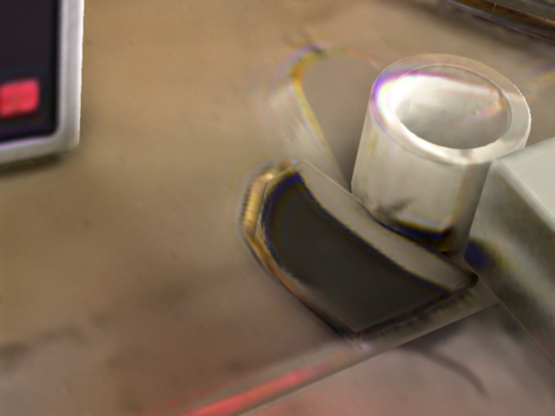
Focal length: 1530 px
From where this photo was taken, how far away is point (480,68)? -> about 425 mm
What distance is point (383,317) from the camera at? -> about 400 mm
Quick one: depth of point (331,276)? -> about 407 mm
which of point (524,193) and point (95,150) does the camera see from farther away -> point (95,150)
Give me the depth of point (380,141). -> about 407 mm
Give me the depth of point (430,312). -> about 410 mm
